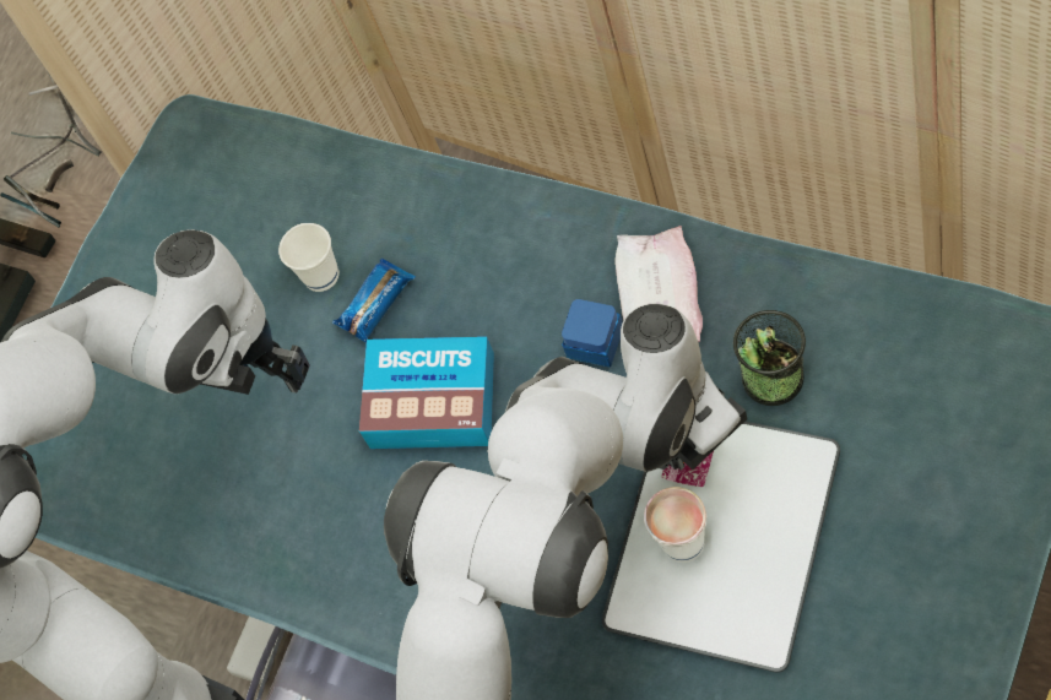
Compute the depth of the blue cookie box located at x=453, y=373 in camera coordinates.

approx. 2.60 m

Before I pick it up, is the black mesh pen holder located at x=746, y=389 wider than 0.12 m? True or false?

false

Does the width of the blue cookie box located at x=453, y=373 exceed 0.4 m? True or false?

false

